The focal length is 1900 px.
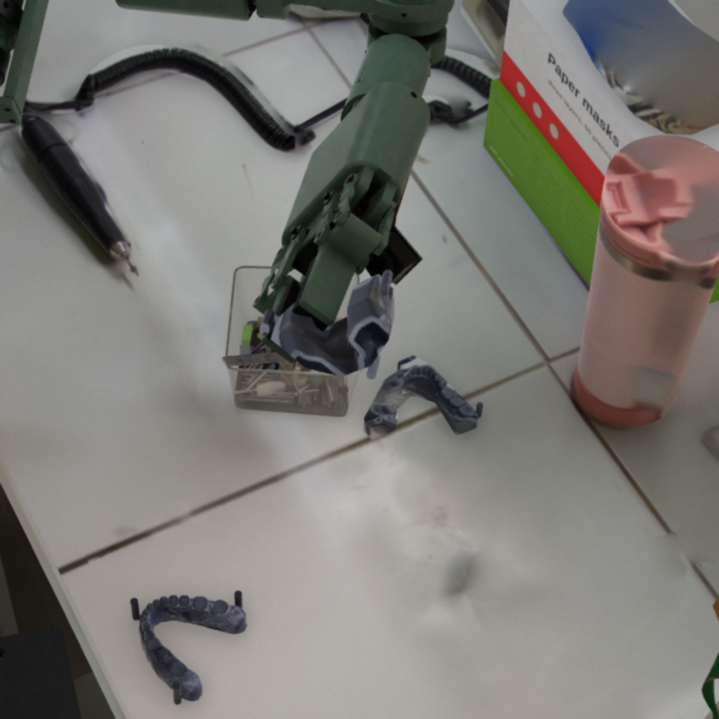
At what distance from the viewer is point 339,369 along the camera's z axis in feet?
3.53

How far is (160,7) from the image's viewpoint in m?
1.33

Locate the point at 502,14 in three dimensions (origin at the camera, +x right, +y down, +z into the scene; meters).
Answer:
(0.120, -0.290, 1.595)

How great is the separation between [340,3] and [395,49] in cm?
5.6

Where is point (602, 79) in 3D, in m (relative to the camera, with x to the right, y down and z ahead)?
(0.176, -0.203, 1.374)

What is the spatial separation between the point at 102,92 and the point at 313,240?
1.620 feet

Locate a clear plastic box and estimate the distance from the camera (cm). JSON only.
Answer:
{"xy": [297, 395], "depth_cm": 137.7}

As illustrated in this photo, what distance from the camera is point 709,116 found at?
4.381 ft

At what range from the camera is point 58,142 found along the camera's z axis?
1.51 m

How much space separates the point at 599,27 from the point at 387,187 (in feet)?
1.03

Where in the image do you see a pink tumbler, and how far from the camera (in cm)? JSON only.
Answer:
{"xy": [639, 377], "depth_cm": 134.6}

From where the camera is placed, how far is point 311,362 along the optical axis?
1.08 m

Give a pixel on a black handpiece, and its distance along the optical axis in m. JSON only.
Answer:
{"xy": [49, 148], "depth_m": 1.507}

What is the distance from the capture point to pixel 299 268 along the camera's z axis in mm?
1155

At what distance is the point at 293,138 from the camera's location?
5.060ft

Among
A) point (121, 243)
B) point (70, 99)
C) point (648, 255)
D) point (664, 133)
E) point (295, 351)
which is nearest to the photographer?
point (295, 351)

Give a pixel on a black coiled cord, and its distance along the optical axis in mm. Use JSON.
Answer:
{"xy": [151, 57], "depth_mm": 1589}

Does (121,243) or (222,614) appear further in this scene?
(121,243)

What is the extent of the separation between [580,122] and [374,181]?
308mm

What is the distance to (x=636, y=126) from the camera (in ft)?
4.42

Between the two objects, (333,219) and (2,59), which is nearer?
(333,219)
